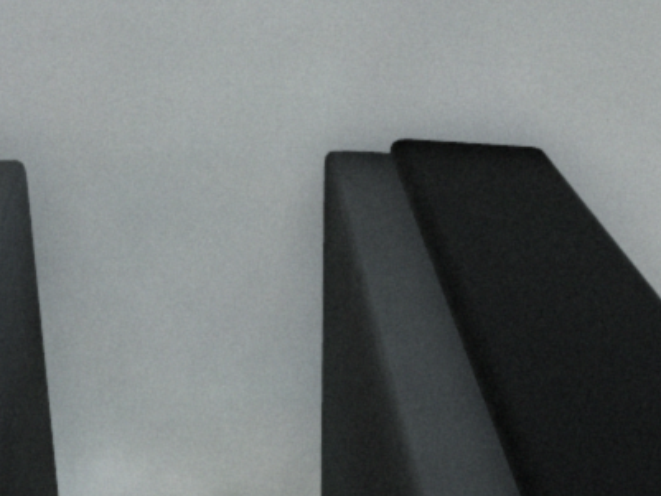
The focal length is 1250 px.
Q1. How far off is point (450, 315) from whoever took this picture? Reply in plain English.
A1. Approximately 45 mm.

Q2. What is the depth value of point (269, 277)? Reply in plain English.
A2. It's roughly 66 mm from the lens.

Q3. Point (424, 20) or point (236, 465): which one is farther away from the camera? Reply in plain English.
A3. Point (236, 465), by depth.

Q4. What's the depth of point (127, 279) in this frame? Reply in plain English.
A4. Roughly 68 mm.

